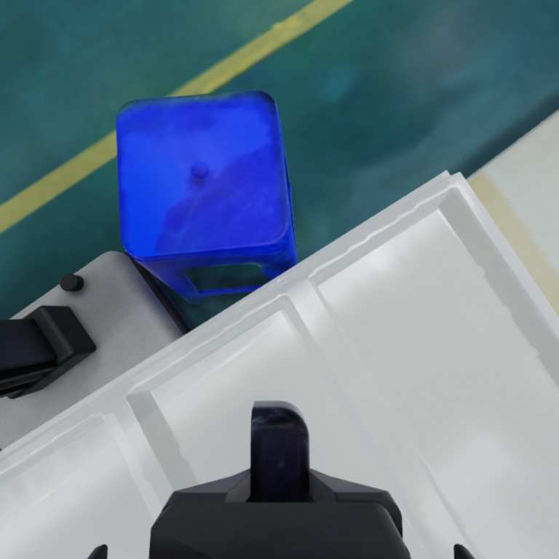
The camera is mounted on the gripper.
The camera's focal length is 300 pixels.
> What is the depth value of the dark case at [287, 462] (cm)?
14.8 centimetres
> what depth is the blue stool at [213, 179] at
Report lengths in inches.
18.3 inches
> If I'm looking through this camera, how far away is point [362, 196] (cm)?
96.1 centimetres
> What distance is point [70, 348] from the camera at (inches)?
24.5 inches
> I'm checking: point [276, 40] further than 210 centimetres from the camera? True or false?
False
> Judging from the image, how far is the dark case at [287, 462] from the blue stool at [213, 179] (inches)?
16.3 inches
